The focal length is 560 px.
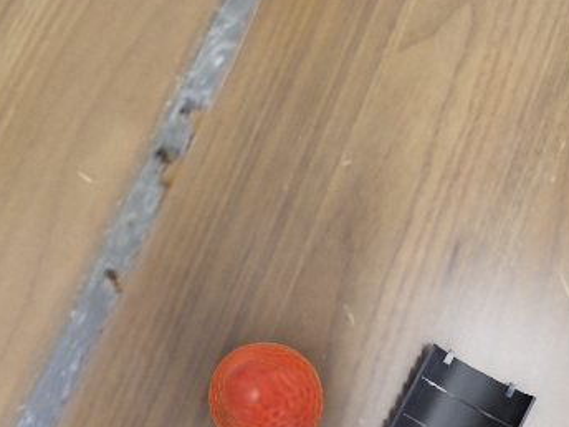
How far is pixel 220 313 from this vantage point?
23.6cm

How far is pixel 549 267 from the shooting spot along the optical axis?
0.227 meters

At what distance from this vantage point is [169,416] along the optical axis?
225 mm

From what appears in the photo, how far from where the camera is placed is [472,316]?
224 millimetres

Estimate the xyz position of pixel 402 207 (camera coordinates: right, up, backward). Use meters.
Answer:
(0.051, 0.002, -0.241)

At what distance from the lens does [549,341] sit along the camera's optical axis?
218 millimetres

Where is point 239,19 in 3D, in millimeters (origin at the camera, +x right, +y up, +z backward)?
(-21, 90, -277)

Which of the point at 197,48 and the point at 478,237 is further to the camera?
the point at 197,48

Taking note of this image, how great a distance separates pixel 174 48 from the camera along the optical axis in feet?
0.905

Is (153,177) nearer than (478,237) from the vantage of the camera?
No

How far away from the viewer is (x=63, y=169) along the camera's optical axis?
0.263 meters

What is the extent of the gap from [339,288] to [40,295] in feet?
0.426

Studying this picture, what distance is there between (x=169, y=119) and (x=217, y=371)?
0.121 meters

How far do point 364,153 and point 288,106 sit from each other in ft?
0.134

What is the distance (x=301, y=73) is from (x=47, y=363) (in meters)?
0.169

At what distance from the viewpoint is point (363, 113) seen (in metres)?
0.256

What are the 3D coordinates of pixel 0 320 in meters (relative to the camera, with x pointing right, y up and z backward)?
(-0.123, -0.047, -0.245)

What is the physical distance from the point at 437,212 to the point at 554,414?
0.303ft

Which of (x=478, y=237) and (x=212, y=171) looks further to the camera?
(x=212, y=171)

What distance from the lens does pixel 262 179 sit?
0.825 ft

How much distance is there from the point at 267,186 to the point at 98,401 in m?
0.115
